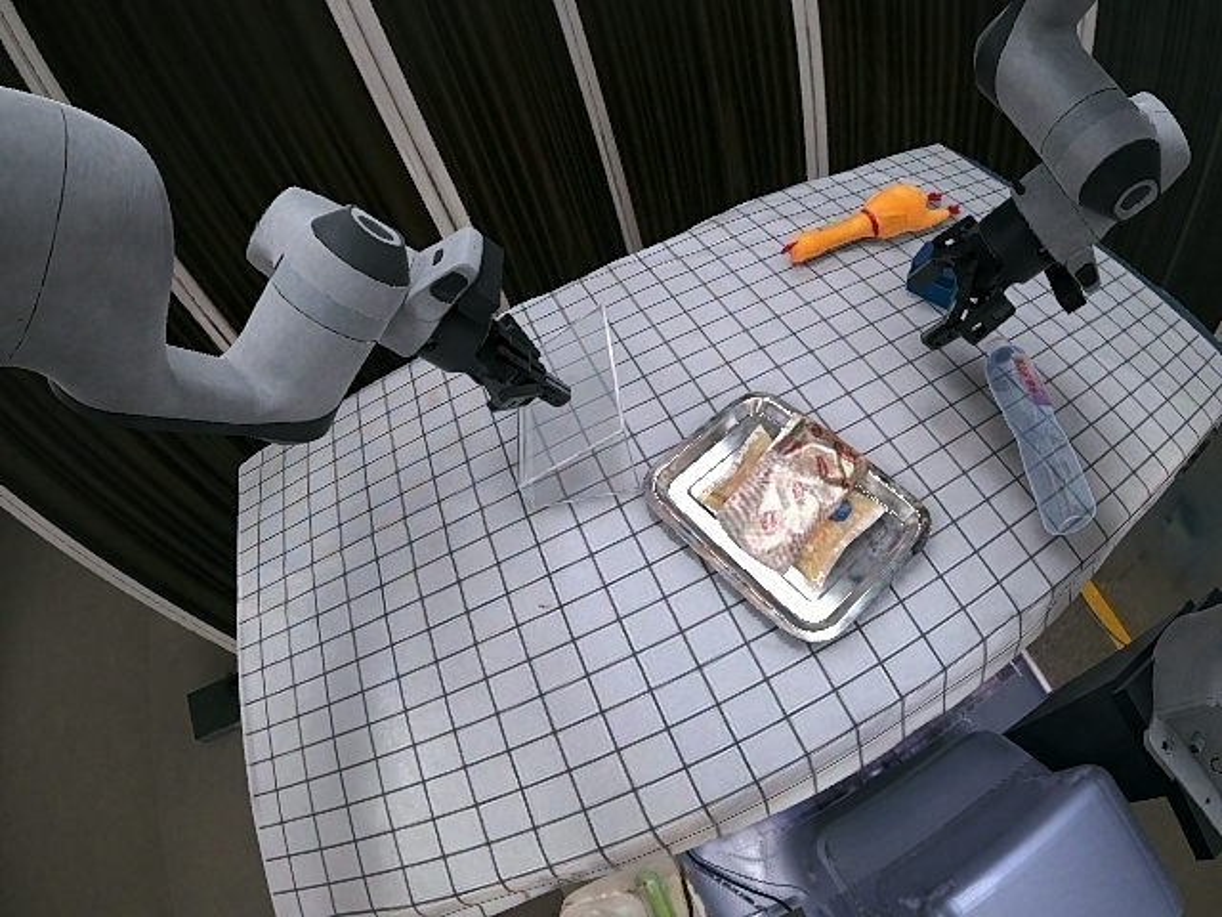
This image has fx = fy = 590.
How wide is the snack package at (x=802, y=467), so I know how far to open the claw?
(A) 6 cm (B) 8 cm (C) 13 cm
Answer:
B
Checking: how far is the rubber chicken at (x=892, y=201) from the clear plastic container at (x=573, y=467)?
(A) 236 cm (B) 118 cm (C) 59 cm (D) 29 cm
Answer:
C
